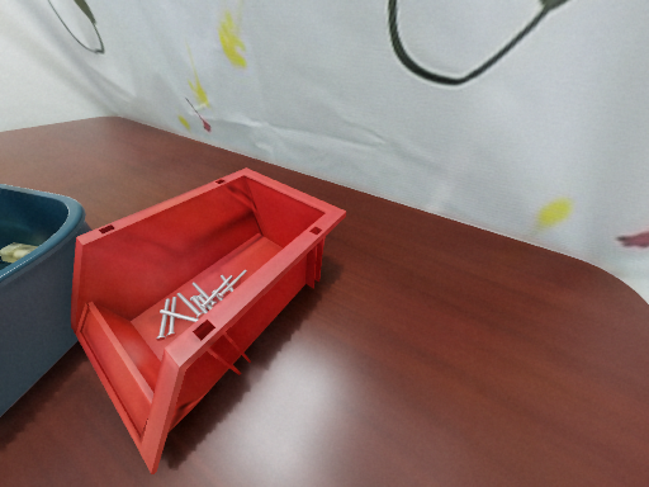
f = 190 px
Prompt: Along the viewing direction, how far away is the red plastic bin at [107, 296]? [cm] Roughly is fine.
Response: 12

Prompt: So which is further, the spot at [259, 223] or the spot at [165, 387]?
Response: spot at [259, 223]

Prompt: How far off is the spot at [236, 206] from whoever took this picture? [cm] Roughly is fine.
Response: 18

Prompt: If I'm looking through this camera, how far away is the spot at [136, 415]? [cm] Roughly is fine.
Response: 9

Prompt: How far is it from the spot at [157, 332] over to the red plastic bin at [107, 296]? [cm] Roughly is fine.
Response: 4

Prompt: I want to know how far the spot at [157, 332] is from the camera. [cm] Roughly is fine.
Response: 14

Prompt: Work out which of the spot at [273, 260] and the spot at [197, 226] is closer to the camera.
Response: spot at [273, 260]

